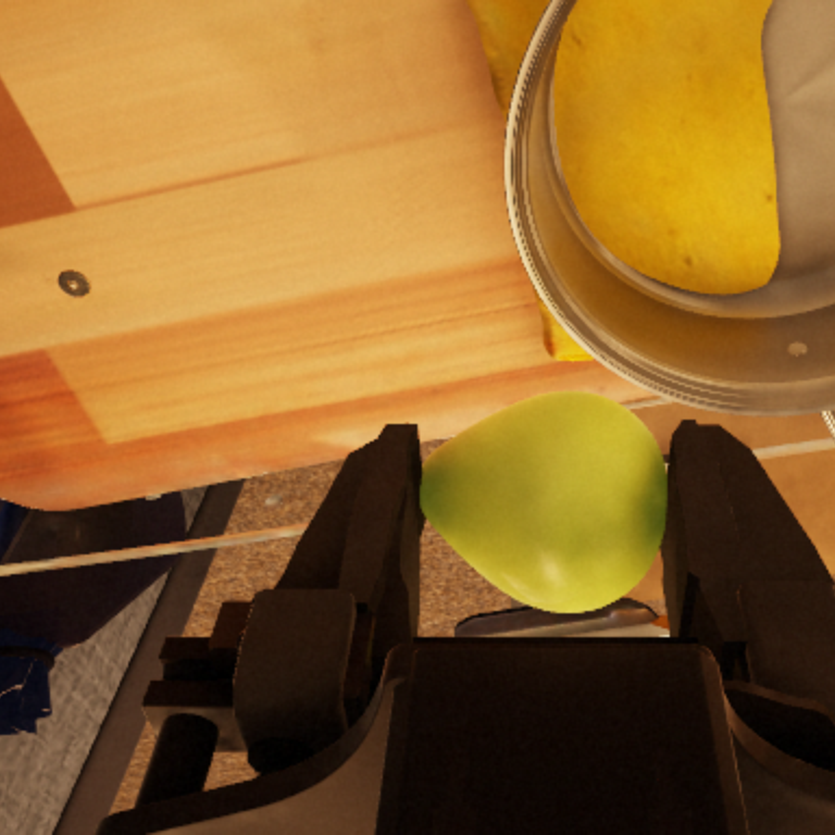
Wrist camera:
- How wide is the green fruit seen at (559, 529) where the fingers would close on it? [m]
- about 0.034 metres
